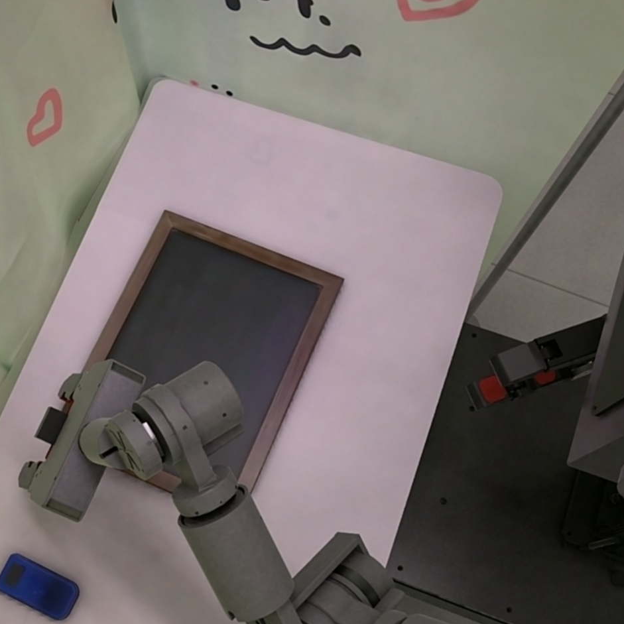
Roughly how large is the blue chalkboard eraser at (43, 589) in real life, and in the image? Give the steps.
Physical span ~ 11.2 cm
Edges: (2, 568), (74, 605)
Span in pixels = sqrt((74 - 2)**2 + (605 - 568)**2) = 81 px
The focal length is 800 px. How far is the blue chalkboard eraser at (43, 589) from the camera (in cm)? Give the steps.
Depth = focal length * physical span / span in pixels = 800 * 11.2 / 81 = 110.6 cm
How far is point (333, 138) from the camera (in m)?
1.301
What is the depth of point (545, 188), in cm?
207.8
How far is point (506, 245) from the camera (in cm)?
203.7
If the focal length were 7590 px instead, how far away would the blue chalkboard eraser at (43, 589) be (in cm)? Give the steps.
Depth = focal length * physical span / span in pixels = 7590 * 11.2 / 81 = 1049.5 cm
